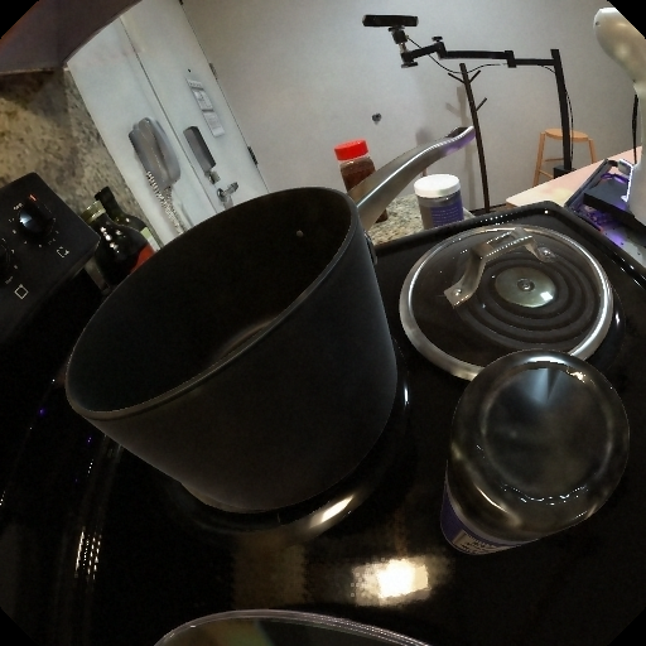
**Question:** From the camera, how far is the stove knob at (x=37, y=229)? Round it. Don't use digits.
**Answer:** seven inches

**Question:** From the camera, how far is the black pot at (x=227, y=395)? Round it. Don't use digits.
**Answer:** three inches

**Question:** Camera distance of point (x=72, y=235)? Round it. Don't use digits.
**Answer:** ten inches

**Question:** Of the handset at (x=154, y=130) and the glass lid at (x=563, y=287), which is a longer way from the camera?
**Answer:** the handset

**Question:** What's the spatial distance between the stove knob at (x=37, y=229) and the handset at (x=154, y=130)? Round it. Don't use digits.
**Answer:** nineteen inches

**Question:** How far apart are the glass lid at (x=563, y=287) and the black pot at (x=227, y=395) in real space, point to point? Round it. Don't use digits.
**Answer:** nine inches

